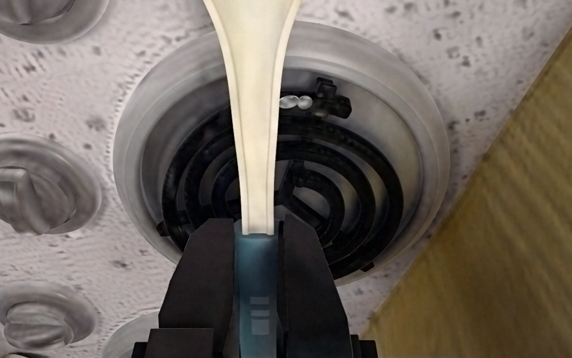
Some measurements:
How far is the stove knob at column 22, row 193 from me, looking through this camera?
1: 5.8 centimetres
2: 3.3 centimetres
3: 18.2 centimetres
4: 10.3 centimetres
3
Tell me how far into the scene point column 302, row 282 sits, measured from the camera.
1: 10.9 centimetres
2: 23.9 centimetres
1
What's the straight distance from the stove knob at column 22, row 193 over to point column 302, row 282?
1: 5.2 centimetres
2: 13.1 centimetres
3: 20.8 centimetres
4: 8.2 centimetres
2
